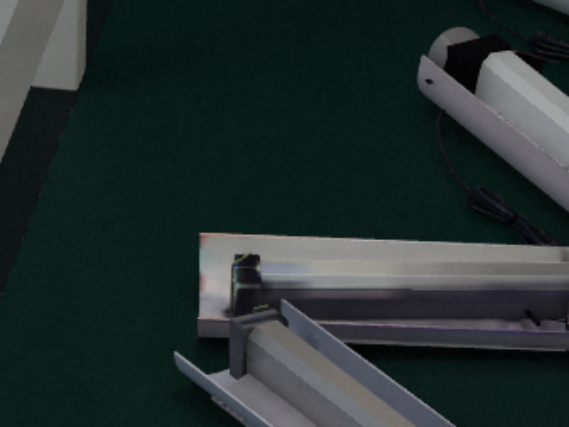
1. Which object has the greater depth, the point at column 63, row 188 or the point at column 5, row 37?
the point at column 63, row 188
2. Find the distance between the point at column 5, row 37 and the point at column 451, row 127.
approximately 6.6 feet
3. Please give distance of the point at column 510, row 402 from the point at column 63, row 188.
approximately 1.6 feet
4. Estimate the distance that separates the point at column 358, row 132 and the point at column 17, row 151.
approximately 0.9 feet
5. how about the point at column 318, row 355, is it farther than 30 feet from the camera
no
